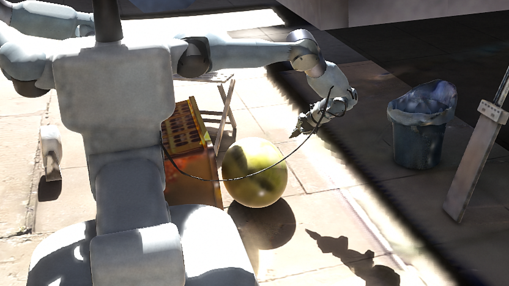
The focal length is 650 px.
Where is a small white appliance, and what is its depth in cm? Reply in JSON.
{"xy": [53, 167], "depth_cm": 259.3}
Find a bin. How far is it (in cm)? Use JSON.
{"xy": [415, 121], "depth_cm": 264.2}
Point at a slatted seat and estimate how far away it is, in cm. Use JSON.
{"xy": [219, 80], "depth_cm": 296.7}
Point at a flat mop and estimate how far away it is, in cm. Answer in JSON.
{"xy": [466, 170], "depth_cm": 233.4}
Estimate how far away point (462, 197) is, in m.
2.317
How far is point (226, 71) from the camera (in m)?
4.099
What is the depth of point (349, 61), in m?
4.247
